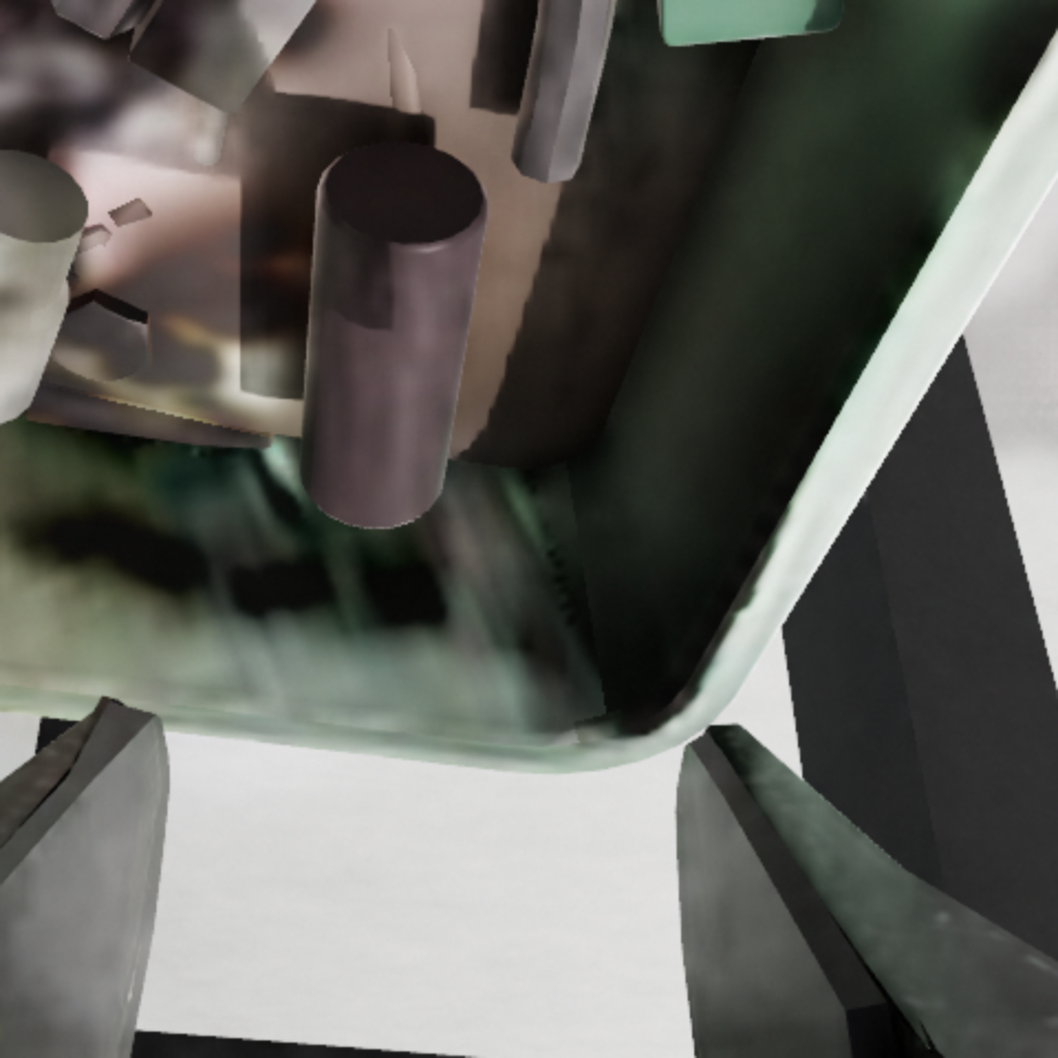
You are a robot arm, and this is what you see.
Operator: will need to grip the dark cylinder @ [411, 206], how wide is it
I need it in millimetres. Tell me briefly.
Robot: To grasp the dark cylinder @ [411, 206], the gripper must open about 18 millimeters.
